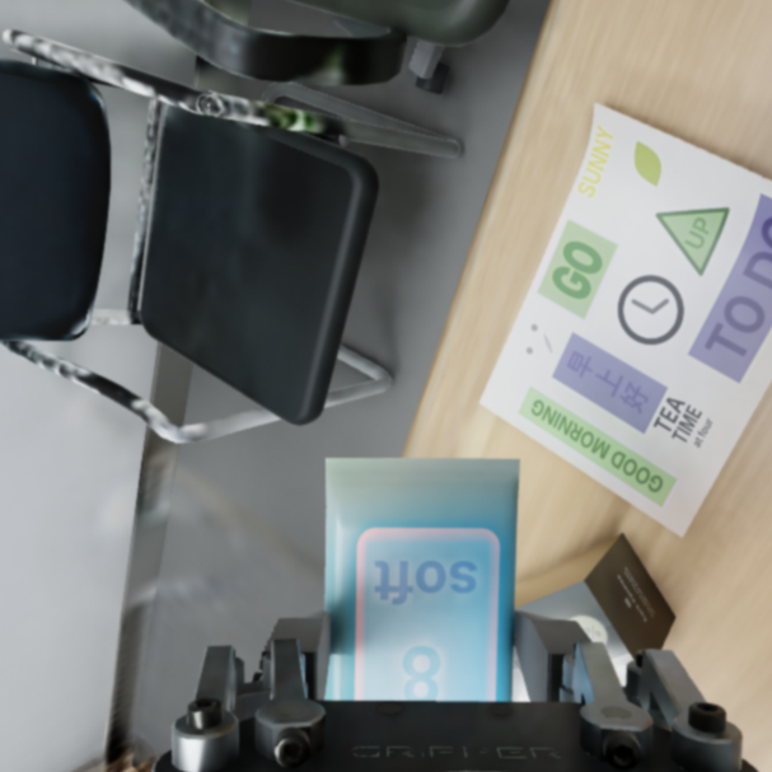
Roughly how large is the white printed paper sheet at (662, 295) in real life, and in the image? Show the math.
Real span: about 18.6 cm
Endpoints: (583, 471), (725, 159)
Span in the image = sqrt((725 - 583)^2 + (471 - 159)^2) = 343 px
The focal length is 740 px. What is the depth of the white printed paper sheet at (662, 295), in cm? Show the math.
Distance = focal length * real span / span in the image = 740 * 18.6 / 343 = 40.1 cm
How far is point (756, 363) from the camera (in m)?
0.387
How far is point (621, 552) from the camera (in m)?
0.440
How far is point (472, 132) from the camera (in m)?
1.263
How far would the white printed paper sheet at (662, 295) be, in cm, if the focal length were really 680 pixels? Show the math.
Distance = focal length * real span / span in the image = 680 * 18.6 / 343 = 36.9 cm
